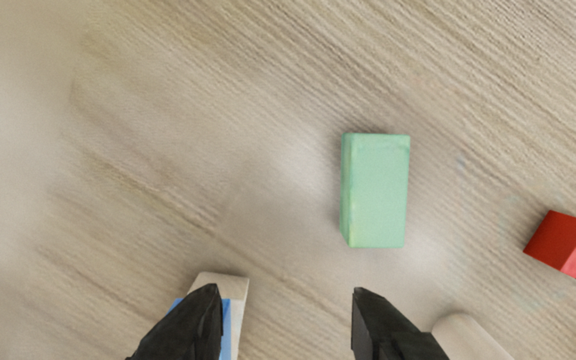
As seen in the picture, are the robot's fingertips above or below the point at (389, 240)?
below

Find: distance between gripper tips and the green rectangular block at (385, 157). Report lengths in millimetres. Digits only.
87

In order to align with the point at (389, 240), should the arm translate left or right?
right

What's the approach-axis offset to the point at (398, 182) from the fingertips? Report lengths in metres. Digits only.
0.044

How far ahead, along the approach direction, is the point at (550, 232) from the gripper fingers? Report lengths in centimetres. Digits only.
6.5

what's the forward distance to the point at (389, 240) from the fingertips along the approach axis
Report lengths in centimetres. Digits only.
4.4

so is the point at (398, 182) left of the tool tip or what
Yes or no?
no

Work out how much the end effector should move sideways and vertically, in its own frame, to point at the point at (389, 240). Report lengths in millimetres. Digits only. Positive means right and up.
52, 15

